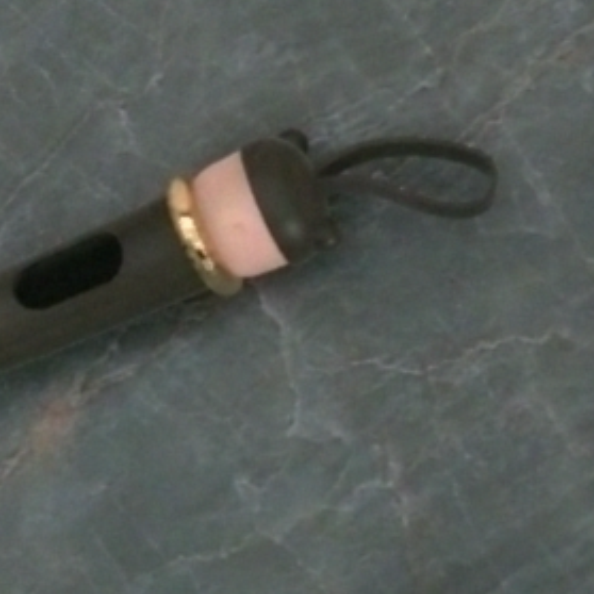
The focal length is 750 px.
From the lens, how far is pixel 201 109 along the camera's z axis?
20.1 centimetres

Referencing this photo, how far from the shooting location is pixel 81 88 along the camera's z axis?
0.211 meters

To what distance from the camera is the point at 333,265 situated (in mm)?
181

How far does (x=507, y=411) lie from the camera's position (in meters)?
0.163

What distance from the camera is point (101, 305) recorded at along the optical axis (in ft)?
0.553

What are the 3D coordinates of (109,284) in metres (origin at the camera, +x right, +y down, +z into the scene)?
(-0.041, -0.002, 0.166)

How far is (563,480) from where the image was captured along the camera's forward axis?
15.7cm

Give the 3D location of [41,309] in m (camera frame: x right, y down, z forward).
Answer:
(-0.057, 0.003, 0.170)

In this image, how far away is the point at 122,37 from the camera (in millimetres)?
212

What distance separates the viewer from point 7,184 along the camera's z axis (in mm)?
208

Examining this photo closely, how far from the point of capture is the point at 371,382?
0.172 metres

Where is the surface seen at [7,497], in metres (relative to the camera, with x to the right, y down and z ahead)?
(-0.071, 0.050, 0.184)
